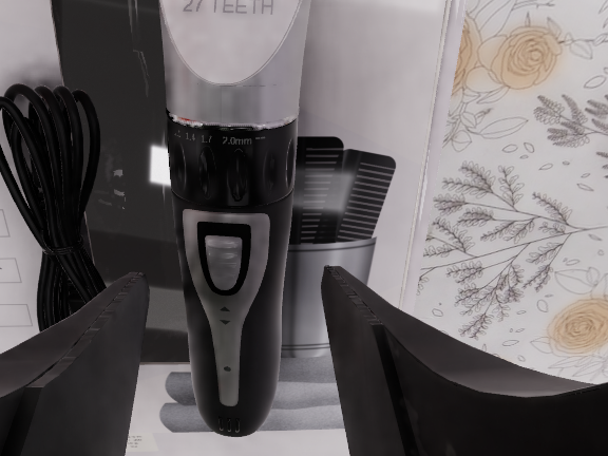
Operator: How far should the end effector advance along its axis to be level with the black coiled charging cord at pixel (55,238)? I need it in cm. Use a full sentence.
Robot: In the pointing direction, the distance still to close between the jaws and the black coiled charging cord at pixel (55,238) is 2.2 cm.
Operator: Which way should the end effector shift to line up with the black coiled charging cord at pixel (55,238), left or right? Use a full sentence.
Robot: To bring the tool in line with the black coiled charging cord at pixel (55,238), nudge it left.
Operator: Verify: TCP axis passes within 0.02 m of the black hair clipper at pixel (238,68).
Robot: no
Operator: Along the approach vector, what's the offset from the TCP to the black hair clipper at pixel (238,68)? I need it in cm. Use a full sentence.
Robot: The remaining forward travel before the fingers are even with the black hair clipper at pixel (238,68) is 2.3 cm.
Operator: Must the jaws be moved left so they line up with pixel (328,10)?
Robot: no
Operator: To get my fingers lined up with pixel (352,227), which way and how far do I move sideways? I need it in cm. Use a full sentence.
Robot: Laterally, pixel (352,227) lies away from the gripper tips by 4.2 cm right.
